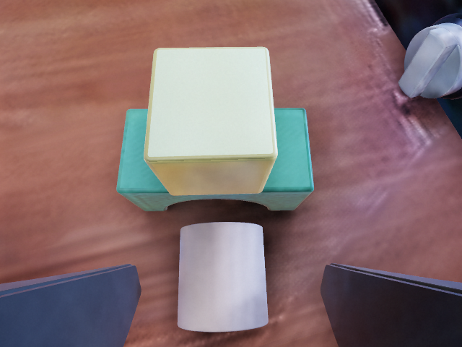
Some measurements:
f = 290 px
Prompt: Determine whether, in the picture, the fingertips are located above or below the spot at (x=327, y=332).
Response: above

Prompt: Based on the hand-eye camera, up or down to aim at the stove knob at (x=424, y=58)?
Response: up

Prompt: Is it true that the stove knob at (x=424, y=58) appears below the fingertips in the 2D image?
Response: no

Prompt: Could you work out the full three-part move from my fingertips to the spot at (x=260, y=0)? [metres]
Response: 0.016 m right, then 0.076 m up, then 0.121 m forward

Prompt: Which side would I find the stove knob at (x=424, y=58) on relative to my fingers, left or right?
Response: right

